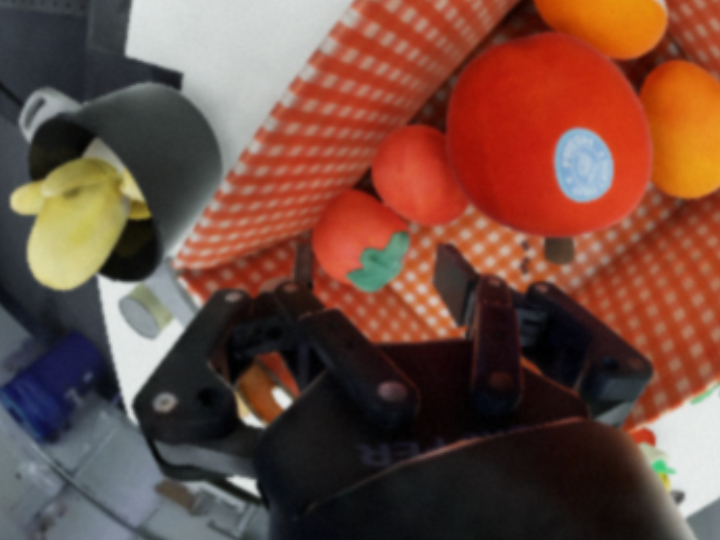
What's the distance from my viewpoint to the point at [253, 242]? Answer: 0.183 meters
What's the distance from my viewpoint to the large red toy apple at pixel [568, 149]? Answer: 0.099 meters
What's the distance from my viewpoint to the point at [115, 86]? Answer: 0.218 meters
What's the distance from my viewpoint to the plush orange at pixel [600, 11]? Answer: 0.089 meters
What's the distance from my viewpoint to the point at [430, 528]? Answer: 0.037 meters
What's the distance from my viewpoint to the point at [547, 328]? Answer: 0.135 meters
